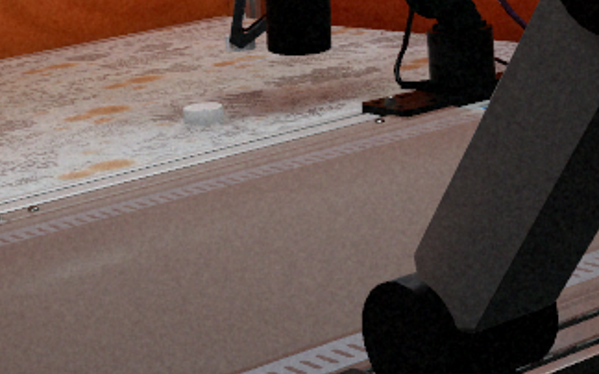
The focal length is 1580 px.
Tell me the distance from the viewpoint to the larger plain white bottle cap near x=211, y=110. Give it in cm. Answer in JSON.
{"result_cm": 151.4}
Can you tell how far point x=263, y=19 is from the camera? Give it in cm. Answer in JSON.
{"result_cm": 148.1}
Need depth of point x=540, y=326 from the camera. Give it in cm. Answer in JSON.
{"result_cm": 62.7}
